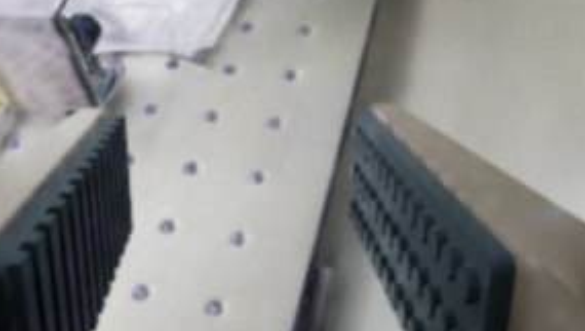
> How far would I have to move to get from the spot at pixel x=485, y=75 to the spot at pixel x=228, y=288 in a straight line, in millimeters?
135 millimetres.
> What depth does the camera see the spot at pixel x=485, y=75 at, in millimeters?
263 millimetres.
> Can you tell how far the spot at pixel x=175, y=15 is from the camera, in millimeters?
280 millimetres.
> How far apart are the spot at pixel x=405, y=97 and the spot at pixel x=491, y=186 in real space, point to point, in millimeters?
198 millimetres.
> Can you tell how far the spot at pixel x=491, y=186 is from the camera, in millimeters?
65 millimetres.
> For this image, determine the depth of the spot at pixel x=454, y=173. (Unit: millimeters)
69 millimetres.
